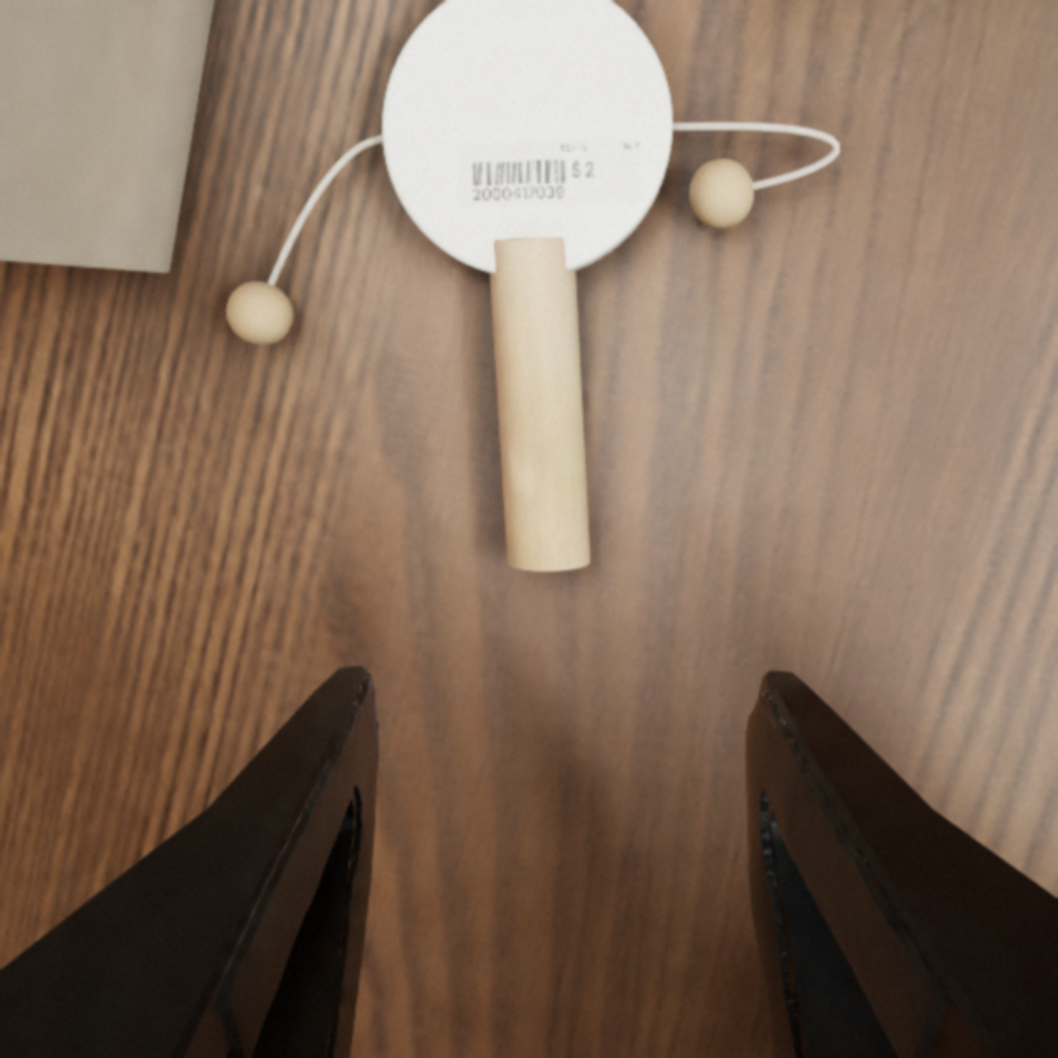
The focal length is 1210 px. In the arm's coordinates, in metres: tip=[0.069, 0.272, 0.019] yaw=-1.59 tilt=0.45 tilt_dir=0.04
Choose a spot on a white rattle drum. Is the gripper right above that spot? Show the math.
White rattle drum: pixel (562, 136)
Going straight down, the gripper lands at: (563, 568)
Offset right in the image ≈ 0.000 m
Offset up in the image ≈ 0.074 m
Image right, in the arm's axes = (cos(yaw), sin(yaw)) = (cos(-1.59), sin(-1.59)) = (-0.019, -1.000)
Image up, in the arm's axes = (-sin(yaw), cos(yaw)) = (1.000, -0.019)
Move = offset right × image right + offset up × image up = 0.000 × (-0.019, -1.000) + 0.074 × (1.000, -0.019) = (0.074, -0.001) m
Goal = tip + move = (0.069, 0.272) + (0.074, -0.001) = (0.143, 0.271) m
Length of the move = √(0.074² + (-0.001)²) = 0.074 m
Lined up (within 0.02 m)? 0.074 ≥ 0.02, so no
